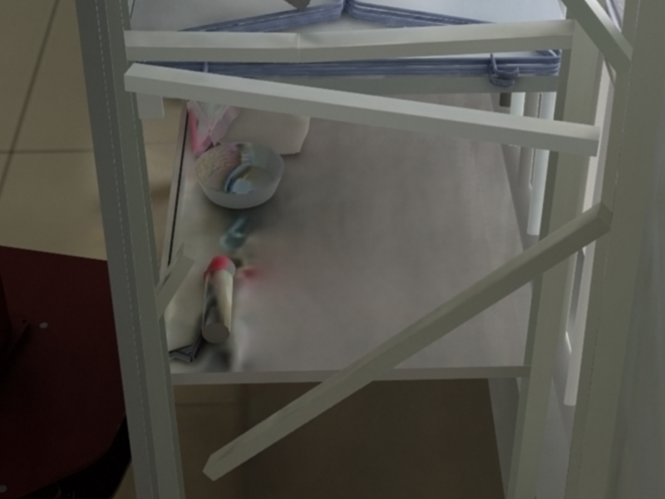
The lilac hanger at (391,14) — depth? Its depth is about 1.46 metres.
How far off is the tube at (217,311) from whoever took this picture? Maybe 1.67 metres.
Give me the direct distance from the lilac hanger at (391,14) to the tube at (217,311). 0.45 metres or so.
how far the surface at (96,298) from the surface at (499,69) Estimated: 0.91 metres.
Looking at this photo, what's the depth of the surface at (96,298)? 2.06 metres.
